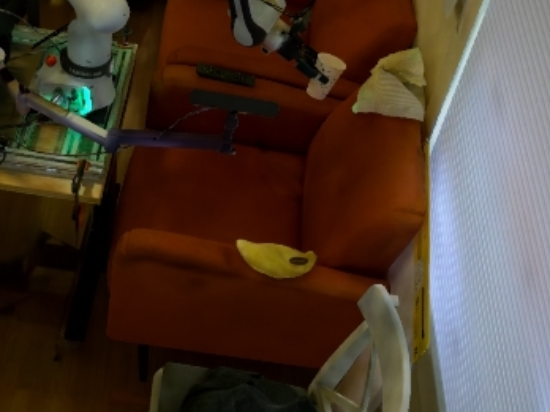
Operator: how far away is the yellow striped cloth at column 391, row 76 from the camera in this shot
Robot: 2.45 m
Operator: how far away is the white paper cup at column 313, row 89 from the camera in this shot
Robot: 2.70 m
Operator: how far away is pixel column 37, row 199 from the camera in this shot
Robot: 3.27 m
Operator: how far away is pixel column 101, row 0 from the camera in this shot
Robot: 2.15 m
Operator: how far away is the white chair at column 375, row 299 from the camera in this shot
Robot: 2.07 m
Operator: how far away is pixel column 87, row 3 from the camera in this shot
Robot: 2.16 m
